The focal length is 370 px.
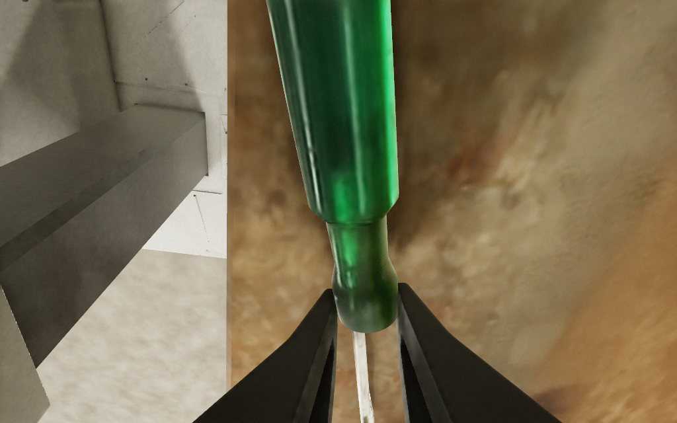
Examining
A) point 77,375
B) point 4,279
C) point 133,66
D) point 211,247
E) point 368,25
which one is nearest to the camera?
point 368,25

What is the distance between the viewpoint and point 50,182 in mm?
367

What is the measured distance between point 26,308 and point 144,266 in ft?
2.952

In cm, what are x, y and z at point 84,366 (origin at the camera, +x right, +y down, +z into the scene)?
(-93.8, 57.4, 136.1)

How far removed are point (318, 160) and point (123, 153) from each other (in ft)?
1.494

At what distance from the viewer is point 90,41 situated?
1.797 feet

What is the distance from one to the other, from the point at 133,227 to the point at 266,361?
0.442 meters

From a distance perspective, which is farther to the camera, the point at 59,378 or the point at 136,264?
the point at 59,378

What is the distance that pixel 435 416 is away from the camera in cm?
6.2

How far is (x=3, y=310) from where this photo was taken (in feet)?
0.834

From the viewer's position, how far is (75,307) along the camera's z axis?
1.167ft

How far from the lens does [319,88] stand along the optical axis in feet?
0.225

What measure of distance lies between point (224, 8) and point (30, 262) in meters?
0.443

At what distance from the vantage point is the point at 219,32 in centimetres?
57.4

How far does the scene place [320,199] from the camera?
0.083 m

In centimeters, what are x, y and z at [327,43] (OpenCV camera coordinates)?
(-0.2, -2.9, 6.4)

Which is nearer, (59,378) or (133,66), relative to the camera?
(133,66)

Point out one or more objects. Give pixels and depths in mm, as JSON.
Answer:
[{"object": "green handled screwdriver", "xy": [354, 183], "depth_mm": 78}]
